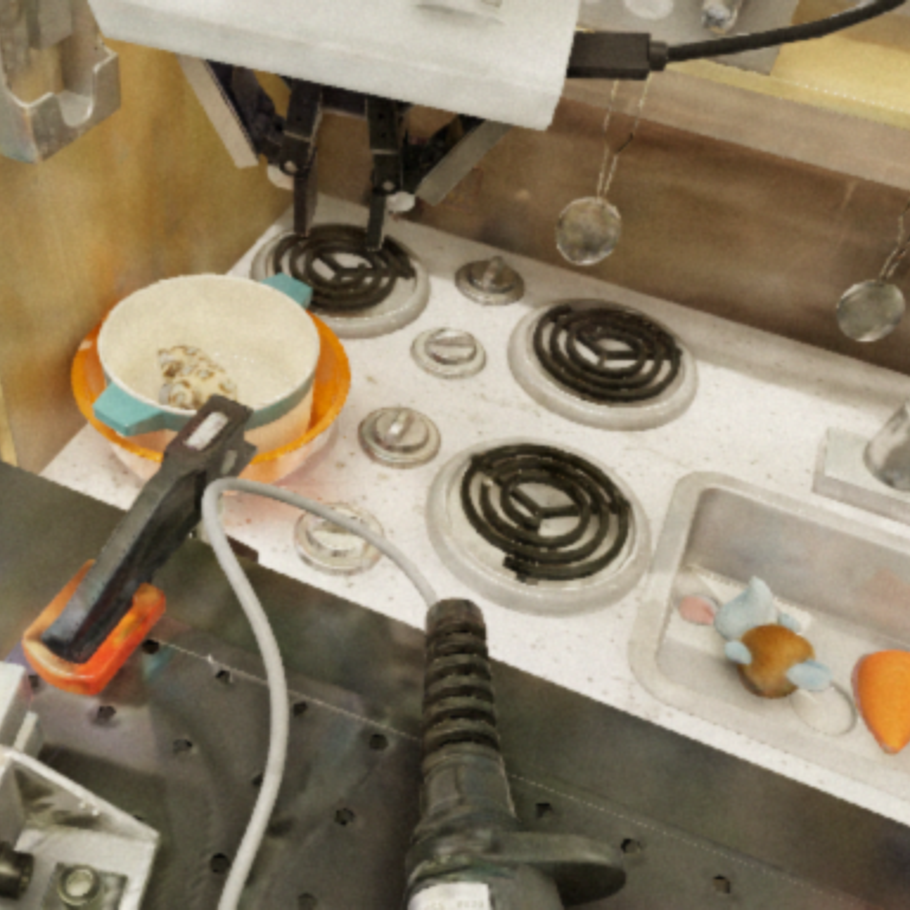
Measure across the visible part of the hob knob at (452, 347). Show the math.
True size ~ 3.6 cm
Endpoints: (424, 347), (475, 347)
Apparent size = 475 - 424 = 51 px
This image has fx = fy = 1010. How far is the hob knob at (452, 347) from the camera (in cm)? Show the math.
Distance from the camera = focal length * true size / apparent size = 1010 * 3.6 / 51 = 71.3 cm
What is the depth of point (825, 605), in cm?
65.9
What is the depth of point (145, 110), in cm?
57.6
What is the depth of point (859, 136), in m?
0.632
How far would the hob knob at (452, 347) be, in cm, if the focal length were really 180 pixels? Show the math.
Distance from the camera = focal length * true size / apparent size = 180 * 3.6 / 51 = 12.7 cm
